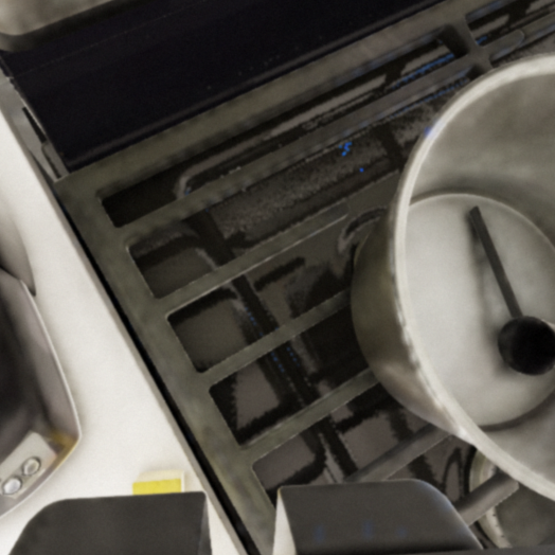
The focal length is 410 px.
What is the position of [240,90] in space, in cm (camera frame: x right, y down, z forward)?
(-2.9, -13.8, 32.0)

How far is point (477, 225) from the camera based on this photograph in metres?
0.274

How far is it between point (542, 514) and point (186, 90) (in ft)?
1.277

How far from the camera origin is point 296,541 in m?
0.039

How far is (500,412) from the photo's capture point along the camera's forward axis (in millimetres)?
253

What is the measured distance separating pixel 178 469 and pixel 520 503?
9.39 inches

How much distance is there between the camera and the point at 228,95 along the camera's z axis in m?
0.317

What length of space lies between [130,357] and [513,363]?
0.792 ft

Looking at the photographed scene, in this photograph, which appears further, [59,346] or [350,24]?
[350,24]

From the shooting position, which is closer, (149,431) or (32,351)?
(32,351)

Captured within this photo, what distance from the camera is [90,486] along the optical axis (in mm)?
234

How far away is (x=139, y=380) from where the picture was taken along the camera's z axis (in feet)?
0.837

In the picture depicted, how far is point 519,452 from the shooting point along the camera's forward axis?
208 mm

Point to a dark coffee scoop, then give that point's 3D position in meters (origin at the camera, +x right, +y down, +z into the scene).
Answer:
(539, 350), at (0.164, 0.047, 0.264)

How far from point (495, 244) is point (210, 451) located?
224 mm

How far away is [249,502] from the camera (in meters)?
0.218

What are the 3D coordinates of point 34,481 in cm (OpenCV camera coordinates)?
(-13.9, 11.7, 21.2)

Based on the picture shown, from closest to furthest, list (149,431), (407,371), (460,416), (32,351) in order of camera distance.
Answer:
(460,416) < (407,371) < (32,351) < (149,431)
